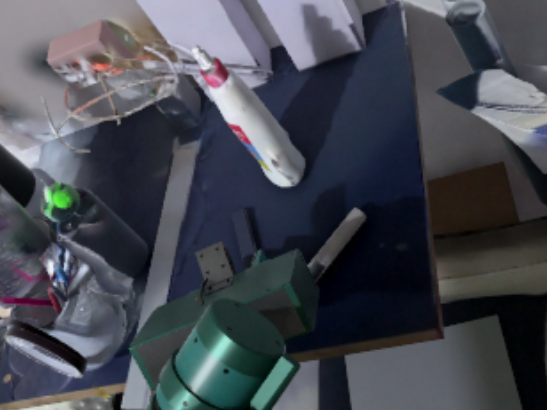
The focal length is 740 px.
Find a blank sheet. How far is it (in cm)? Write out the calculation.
Location: (476, 384)
Edges: (351, 409), (513, 371)
Apparent size = √((513 - 351)² + (409 - 371)²) = 166 px
Real size ≈ 21.1 cm
Distance = focal length × real size / apparent size = 740 × 21.1 / 166 = 94.1 cm
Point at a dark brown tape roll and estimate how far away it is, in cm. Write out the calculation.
Location: (55, 350)
Edges: (5, 332), (85, 372)
Apparent size = √((85 - 5)² + (372 - 332)²) = 89 px
Real size ≈ 8.9 cm
Distance = focal length × real size / apparent size = 740 × 8.9 / 89 = 74.0 cm
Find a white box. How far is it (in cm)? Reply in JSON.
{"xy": [194, 13], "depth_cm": 83.6}
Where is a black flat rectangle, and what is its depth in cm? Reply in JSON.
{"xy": [524, 338], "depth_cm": 94.5}
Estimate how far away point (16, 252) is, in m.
0.75
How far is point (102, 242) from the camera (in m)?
0.81
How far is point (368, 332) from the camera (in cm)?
68.2
